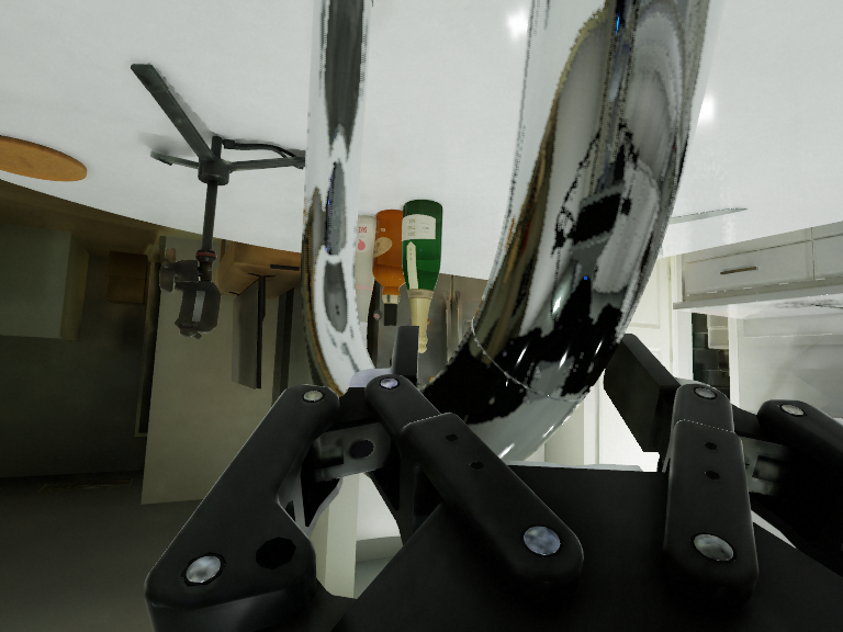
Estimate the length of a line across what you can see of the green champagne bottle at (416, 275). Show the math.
Physical size ≈ 7.1 cm
Opposite edges: (403, 275), (437, 276)
Size in the image = √((437 − 403)² + (276 − 275)²) = 34 px
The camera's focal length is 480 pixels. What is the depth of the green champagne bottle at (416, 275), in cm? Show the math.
Depth = focal length × physical size / size in the image = 480 × 7.1 / 34 = 100.2 cm
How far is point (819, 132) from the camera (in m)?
0.67
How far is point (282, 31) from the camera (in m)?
0.51
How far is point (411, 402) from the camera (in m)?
0.11
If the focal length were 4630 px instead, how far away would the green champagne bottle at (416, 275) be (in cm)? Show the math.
Depth = focal length × physical size / size in the image = 4630 × 7.1 / 34 = 966.9 cm
